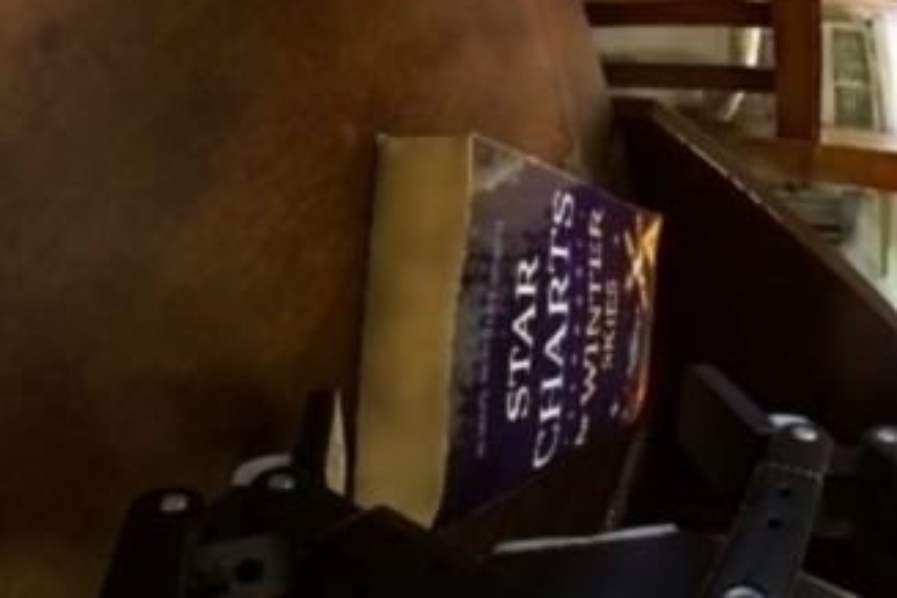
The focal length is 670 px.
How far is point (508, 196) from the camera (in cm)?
17.8
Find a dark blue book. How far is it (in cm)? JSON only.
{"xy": [456, 303], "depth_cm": 16.2}
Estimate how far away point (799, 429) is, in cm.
11.5
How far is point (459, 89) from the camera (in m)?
0.206
